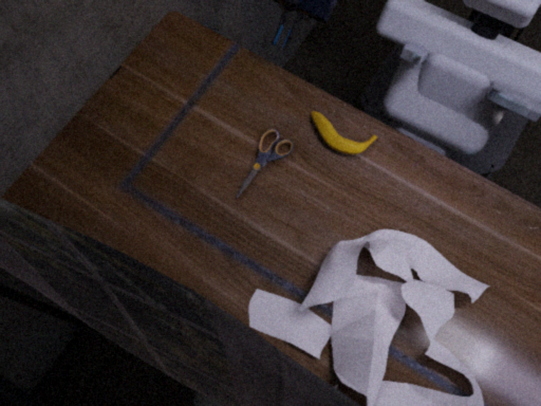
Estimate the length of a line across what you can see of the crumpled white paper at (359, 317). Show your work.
Actual span ~ 41.6 cm
Opposite edges: (249, 317), (451, 317)
Apparent span = 451 - 249 = 202 px
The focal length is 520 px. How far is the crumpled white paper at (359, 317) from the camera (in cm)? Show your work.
Distance = focal length * actual span / apparent span = 520 * 41.6 / 202 = 107.1 cm
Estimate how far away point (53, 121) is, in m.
1.253
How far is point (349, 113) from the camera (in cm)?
129.6
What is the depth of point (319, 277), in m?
1.096
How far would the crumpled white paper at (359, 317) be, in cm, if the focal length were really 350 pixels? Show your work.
Distance = focal length * actual span / apparent span = 350 * 41.6 / 202 = 72.1 cm
